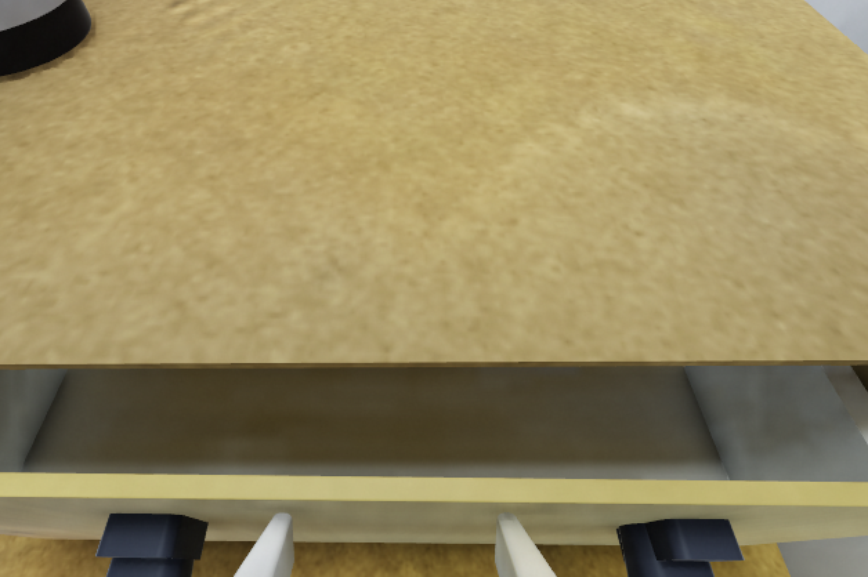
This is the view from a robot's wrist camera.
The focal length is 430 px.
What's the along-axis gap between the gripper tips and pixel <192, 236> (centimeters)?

Approx. 1.6 centimeters

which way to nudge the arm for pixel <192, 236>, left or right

Left

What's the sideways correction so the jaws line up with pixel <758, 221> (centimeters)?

11.0 centimeters right

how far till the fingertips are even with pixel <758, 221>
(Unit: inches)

Approx. 0.9 inches

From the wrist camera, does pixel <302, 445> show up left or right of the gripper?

Left

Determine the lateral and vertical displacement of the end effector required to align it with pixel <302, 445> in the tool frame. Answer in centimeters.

4.7 centimeters left, 2.8 centimeters down

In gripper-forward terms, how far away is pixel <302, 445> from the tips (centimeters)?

Approx. 9.1 centimeters

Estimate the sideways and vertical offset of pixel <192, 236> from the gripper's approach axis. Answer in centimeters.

5.9 centimeters left, 8.6 centimeters up

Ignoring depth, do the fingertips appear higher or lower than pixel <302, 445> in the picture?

Lower

